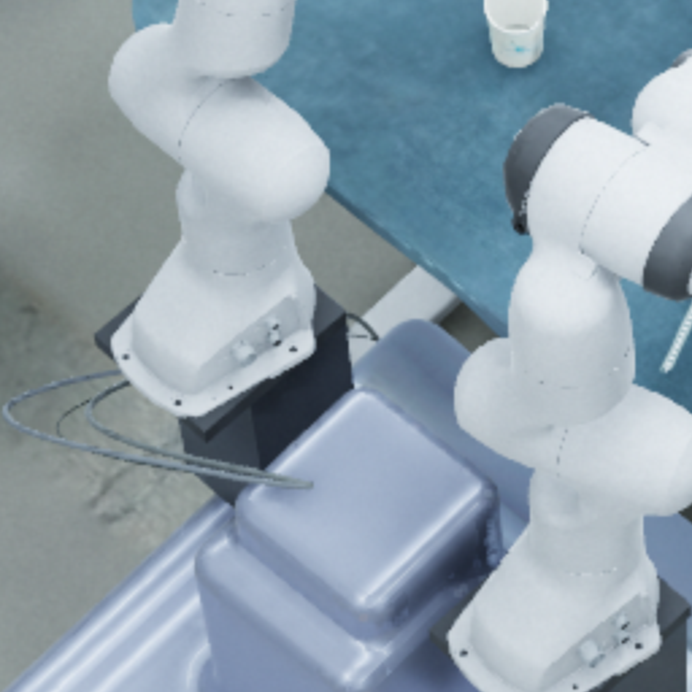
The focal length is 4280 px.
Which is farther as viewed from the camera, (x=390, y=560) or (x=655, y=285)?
(x=390, y=560)

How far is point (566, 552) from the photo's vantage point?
4.118 m

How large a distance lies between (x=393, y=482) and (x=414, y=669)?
0.199 m

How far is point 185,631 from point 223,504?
155 millimetres

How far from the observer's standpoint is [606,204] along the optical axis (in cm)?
370.3

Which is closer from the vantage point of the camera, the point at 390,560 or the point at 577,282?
the point at 577,282

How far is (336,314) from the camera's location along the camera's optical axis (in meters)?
4.480

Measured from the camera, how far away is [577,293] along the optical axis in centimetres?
373.9

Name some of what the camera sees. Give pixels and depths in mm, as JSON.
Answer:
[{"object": "white paper cup", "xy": [509, 31], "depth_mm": 4582}]

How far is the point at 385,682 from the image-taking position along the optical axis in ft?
14.307

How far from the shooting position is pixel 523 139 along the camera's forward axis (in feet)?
12.289

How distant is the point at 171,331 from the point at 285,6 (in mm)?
475

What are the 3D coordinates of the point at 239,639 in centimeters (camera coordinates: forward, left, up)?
(447.0, 11.1, -30.6)

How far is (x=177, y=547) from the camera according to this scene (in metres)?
4.757

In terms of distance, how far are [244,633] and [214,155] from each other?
56.1 centimetres

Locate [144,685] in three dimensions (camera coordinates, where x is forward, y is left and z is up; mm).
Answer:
(4693, 220, -371)

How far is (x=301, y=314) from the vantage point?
443.7 cm
